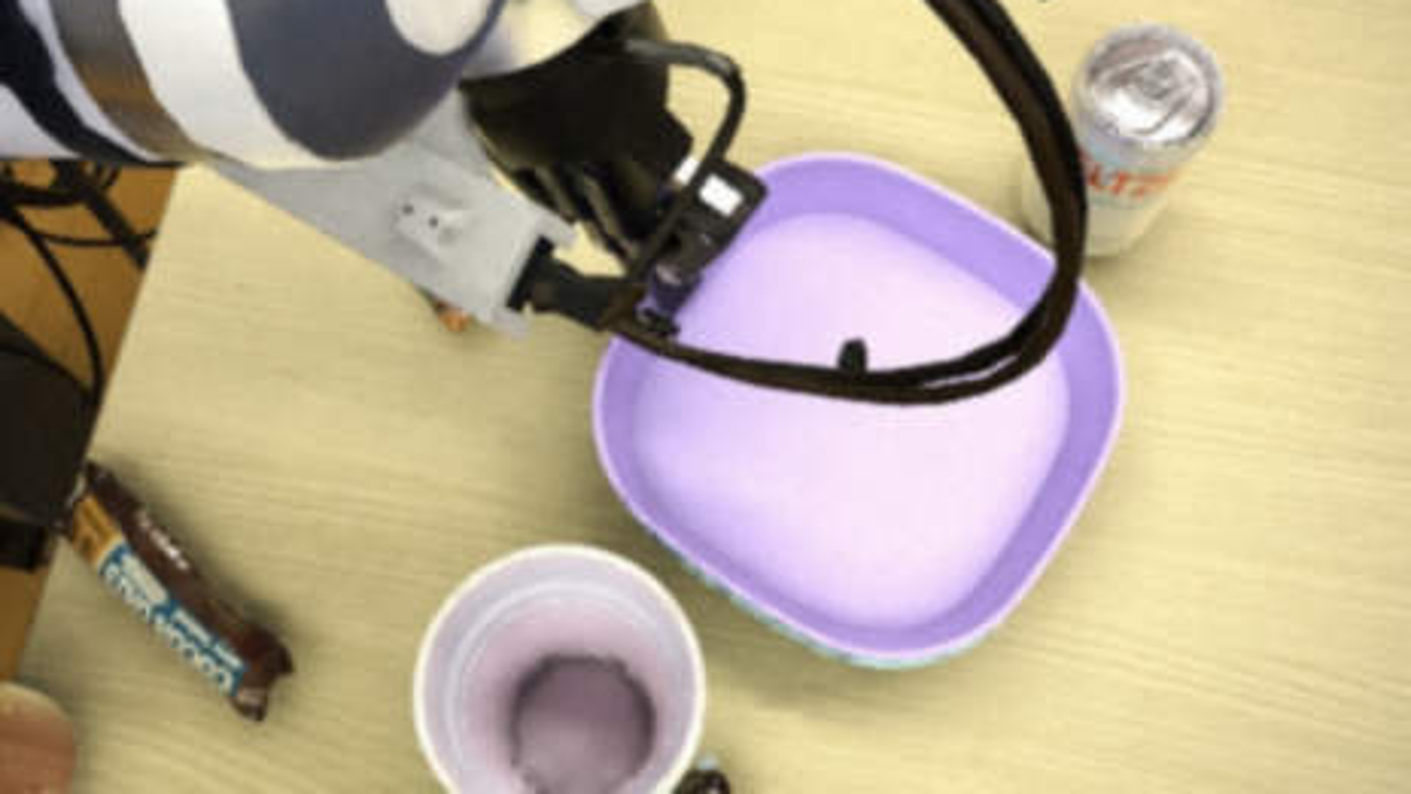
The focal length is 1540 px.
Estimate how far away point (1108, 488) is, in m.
0.637
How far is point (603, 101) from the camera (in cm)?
47.7
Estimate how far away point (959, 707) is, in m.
0.609
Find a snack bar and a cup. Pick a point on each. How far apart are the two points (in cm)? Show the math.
Snack bar: at (135, 536), depth ≈ 61.1 cm
Cup: at (603, 658), depth ≈ 60.4 cm
Offset across the image ≈ 19.2 cm
Depth offset = 61.1 - 60.4 = 0.7 cm
Distance = √(offset across the image² + depth offset²) = √(19.2² + 0.7²) = 19.2 cm
